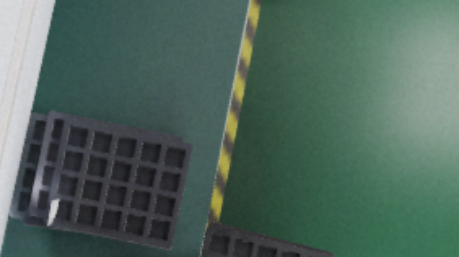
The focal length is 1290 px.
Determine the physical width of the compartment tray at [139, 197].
0.37 meters
